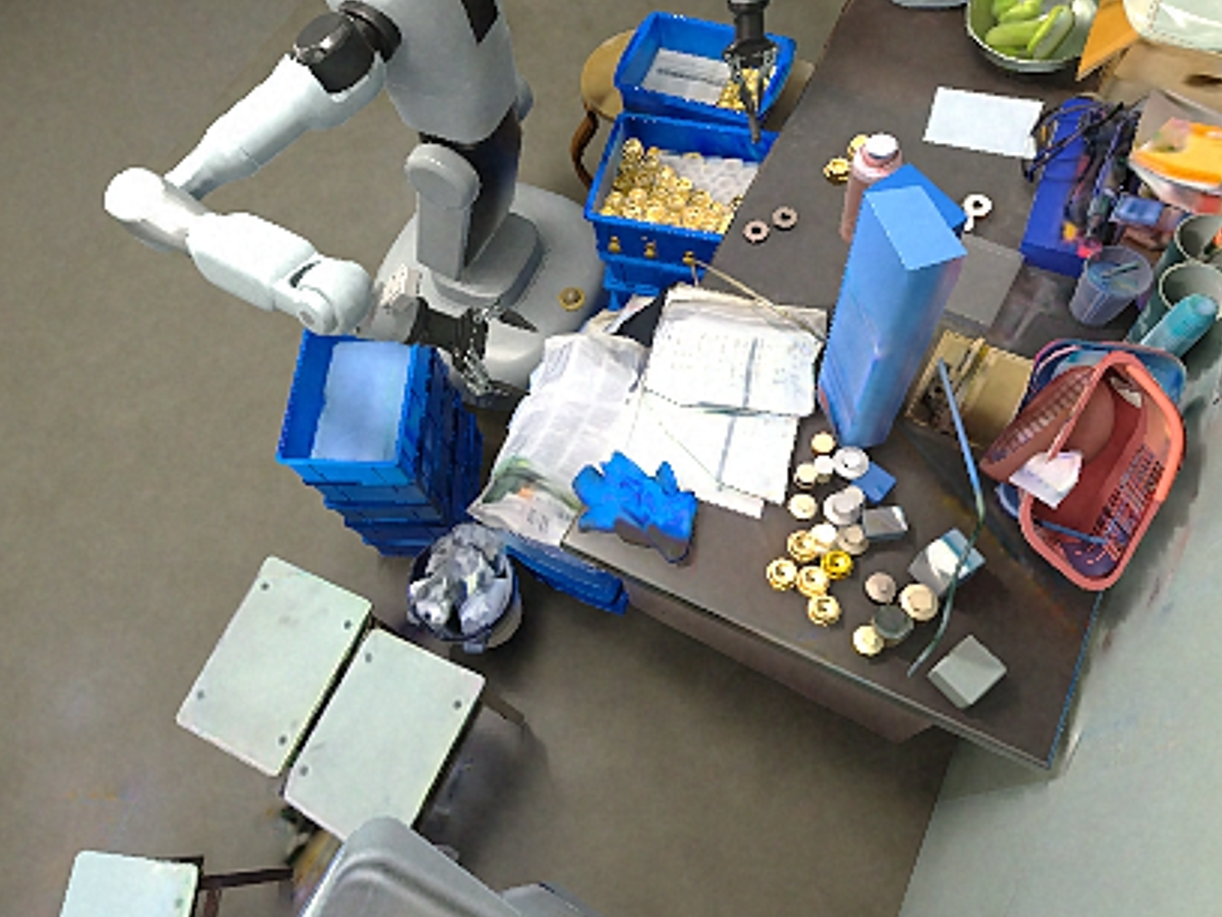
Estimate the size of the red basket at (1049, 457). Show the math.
True size ≈ 22.8 cm
Edges: (1027, 541), (1162, 390)
Size in the image = √((1162 − 1027)² + (541 − 390)²) = 203 px
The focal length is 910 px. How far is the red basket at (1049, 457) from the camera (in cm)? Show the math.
Distance from the camera = focal length × true size / size in the image = 910 × 22.8 / 203 = 102.2 cm
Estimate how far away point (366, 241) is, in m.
2.64
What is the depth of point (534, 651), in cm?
203.8
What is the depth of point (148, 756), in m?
2.09
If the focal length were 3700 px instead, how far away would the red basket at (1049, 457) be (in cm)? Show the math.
Distance from the camera = focal length × true size / size in the image = 3700 × 22.8 / 203 = 415.6 cm
